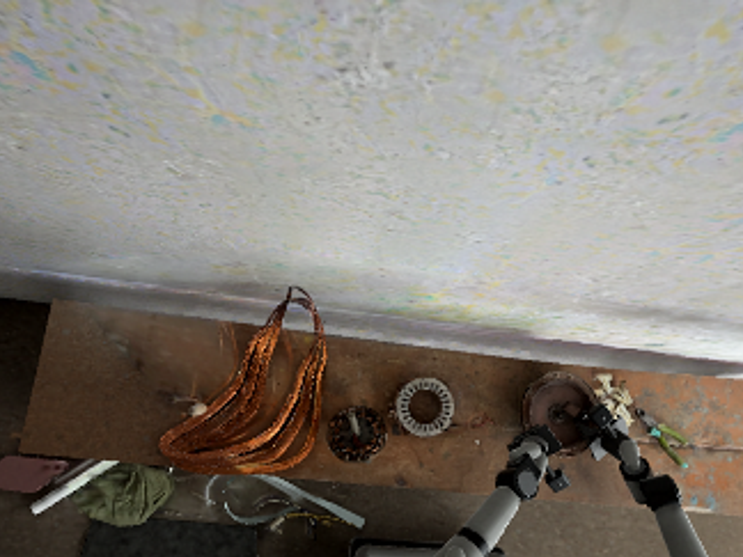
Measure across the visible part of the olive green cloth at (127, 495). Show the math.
Physical size ≈ 19.0 cm
Edge pixels: (105, 471), (146, 517)
Size in pixels = √((146 - 105)² + (517 - 471)²) = 62 px
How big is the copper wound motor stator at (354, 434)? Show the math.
Physical size ≈ 14.2 cm
Edge pixels: (325, 434), (387, 434)
Size in pixels = 387 - 325 = 62 px
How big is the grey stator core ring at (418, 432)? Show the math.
Physical size ≈ 14.5 cm
Edge pixels: (420, 375), (420, 437)
Size in pixels = 437 - 375 = 62 px
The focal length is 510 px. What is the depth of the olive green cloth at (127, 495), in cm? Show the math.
Depth = focal length · physical size / size in pixels = 510 · 19.0 / 62 = 156.3 cm
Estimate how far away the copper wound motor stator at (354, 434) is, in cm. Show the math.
Depth = focal length · physical size / size in pixels = 510 · 14.2 / 62 = 116.8 cm
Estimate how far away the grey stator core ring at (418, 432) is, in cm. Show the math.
Depth = focal length · physical size / size in pixels = 510 · 14.5 / 62 = 119.3 cm
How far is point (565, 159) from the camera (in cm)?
51.5
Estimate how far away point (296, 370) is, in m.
1.212
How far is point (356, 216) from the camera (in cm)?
71.1
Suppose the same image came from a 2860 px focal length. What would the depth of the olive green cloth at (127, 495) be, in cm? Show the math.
Depth = focal length · physical size / size in pixels = 2860 · 19.0 / 62 = 876.5 cm
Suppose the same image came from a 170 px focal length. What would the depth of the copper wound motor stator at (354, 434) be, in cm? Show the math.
Depth = focal length · physical size / size in pixels = 170 · 14.2 / 62 = 38.9 cm
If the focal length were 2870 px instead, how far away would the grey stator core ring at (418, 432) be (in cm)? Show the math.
Depth = focal length · physical size / size in pixels = 2870 · 14.5 / 62 = 671.2 cm
